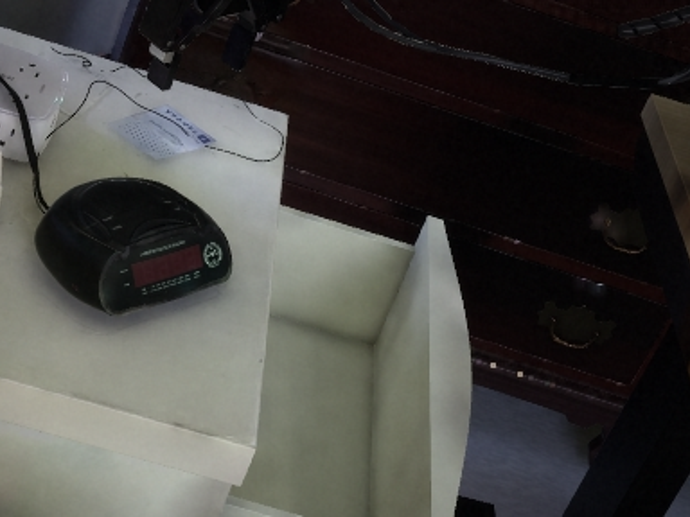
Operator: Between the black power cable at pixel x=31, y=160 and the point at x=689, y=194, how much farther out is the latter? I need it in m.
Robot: ~0.34 meters
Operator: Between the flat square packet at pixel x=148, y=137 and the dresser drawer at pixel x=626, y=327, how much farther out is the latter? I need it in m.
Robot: ~0.91 meters
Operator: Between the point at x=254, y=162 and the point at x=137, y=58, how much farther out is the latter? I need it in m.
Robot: ~0.69 meters
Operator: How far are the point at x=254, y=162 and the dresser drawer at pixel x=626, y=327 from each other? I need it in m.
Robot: ~1.00 meters
